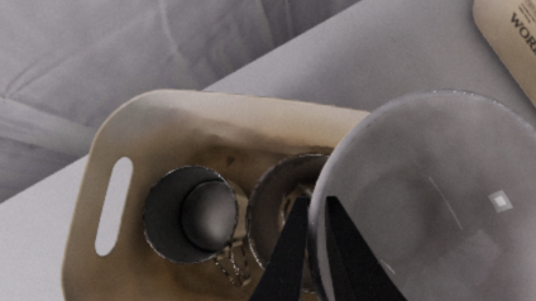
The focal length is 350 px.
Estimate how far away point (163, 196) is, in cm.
33.1
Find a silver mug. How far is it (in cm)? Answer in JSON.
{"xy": [199, 220], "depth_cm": 37.2}
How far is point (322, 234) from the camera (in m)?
0.159
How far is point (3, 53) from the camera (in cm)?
32.0
